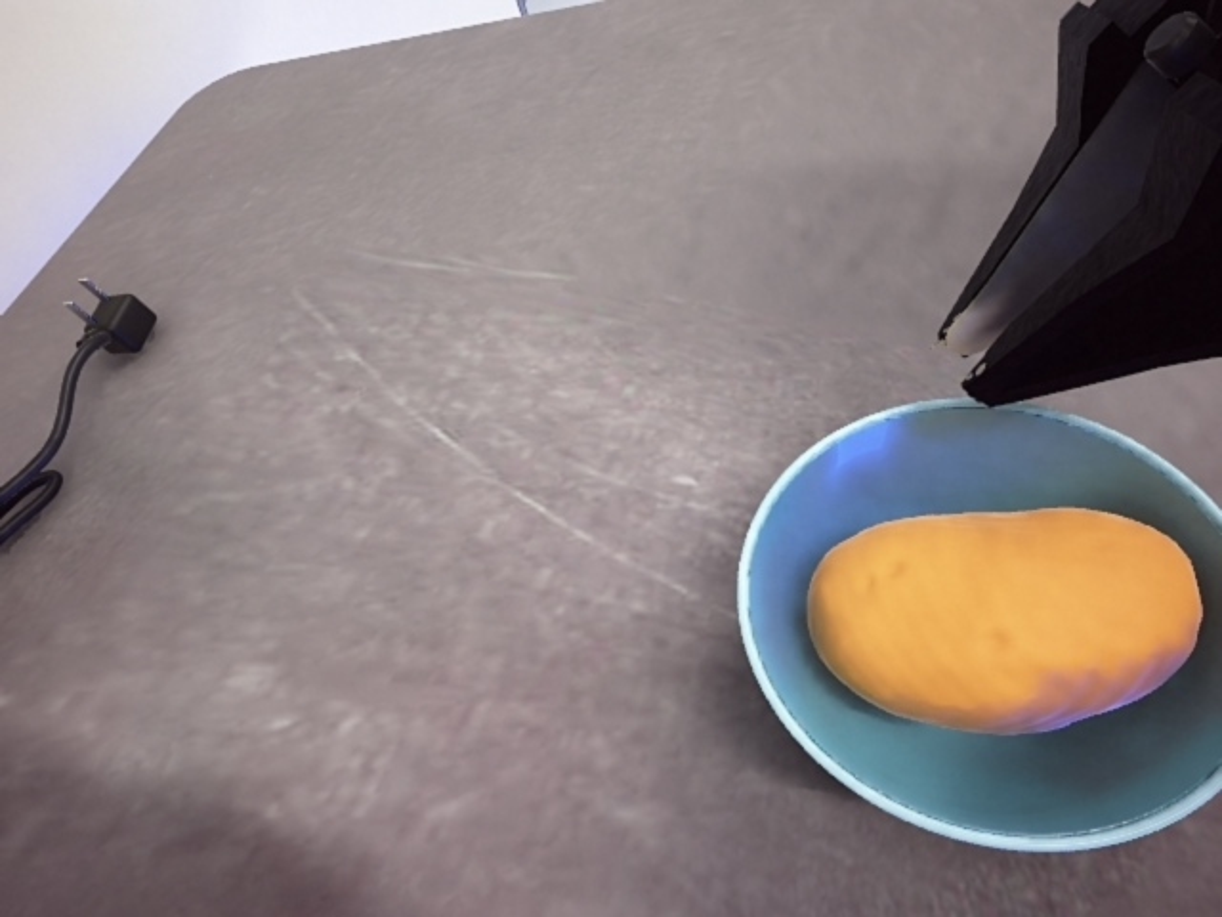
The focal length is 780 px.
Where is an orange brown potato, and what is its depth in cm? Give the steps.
Location: (917, 604)
Endpoints: (999, 512), (1011, 735)
Size in the image = sqrt((1011 - 999)**2 + (735 - 512)**2) = 223 px
True size ~ 5.4 cm
Distance from the camera = focal length * true size / size in the image = 780 * 5.4 / 223 = 18.9 cm
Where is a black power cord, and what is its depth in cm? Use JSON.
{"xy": [117, 331], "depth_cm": 43.9}
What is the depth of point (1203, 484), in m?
0.252
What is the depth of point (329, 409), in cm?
38.5
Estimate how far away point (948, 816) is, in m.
0.180
